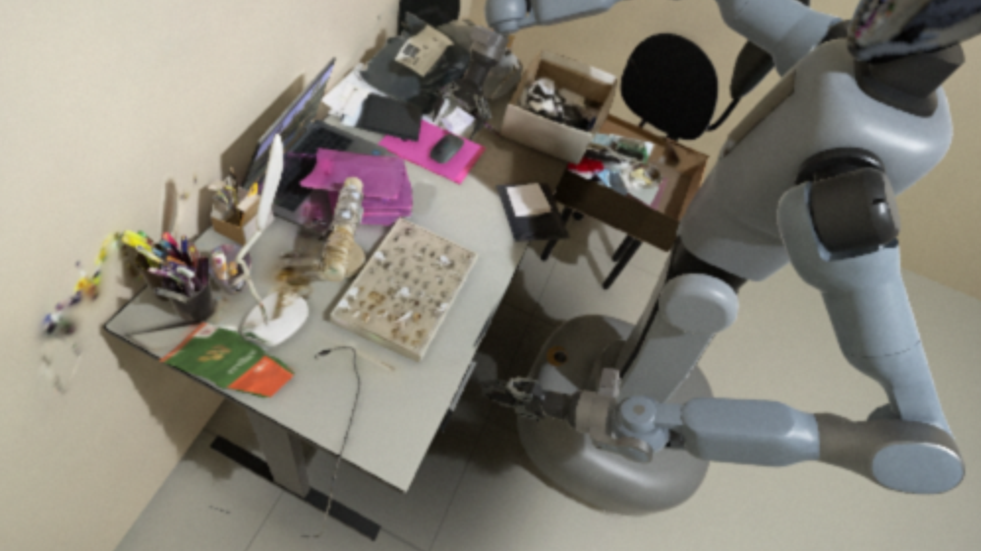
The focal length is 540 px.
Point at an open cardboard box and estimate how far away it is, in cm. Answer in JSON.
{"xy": [563, 73], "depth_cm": 154.9}
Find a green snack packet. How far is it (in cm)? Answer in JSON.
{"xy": [207, 357], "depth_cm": 94.7}
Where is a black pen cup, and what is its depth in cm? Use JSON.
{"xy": [175, 286], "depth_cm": 99.2}
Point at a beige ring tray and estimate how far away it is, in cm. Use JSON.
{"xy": [403, 262], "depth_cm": 111.2}
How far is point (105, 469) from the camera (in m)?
1.209
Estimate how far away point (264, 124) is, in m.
1.238
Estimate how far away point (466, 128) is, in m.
1.429
